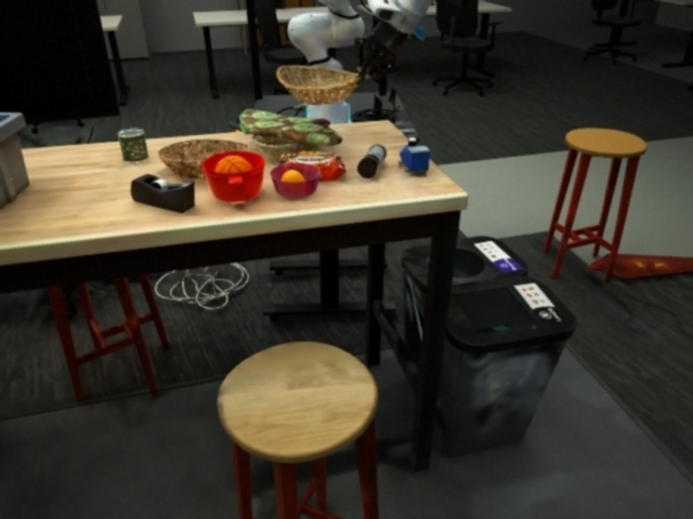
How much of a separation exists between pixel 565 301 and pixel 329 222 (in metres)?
1.784

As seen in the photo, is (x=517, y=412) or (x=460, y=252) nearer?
(x=517, y=412)

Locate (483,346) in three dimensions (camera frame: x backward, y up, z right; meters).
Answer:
(-1.553, -0.243, 0.382)

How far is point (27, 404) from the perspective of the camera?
2098 mm

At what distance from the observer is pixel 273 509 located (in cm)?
172.2

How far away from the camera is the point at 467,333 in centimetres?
159.2

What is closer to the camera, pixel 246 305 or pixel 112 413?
pixel 112 413

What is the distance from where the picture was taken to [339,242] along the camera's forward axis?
4.291 feet

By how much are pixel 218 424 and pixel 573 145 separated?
192.5 centimetres

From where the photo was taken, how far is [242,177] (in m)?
1.227

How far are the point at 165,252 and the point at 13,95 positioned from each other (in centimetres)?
150.3

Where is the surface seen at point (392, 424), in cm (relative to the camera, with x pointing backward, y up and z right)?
(-201.0, -59.6, 16.6)

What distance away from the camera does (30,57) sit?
2163 millimetres

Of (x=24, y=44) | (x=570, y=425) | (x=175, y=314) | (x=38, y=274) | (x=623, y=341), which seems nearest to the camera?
(x=38, y=274)

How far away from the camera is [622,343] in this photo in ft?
7.817

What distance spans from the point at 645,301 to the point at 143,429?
7.493 feet

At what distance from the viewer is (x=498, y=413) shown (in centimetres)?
179.3
